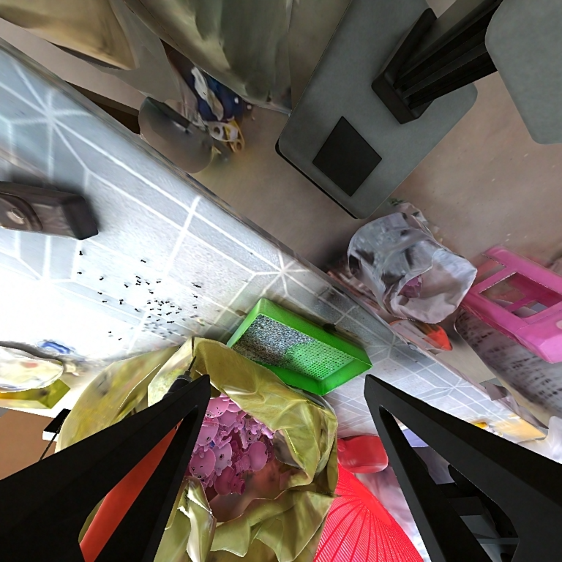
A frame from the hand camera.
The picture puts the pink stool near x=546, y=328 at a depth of 72.3 centimeters.
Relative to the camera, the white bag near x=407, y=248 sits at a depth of 63.9 centimeters.
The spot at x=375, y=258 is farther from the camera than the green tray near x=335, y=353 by 42.4 centimeters.
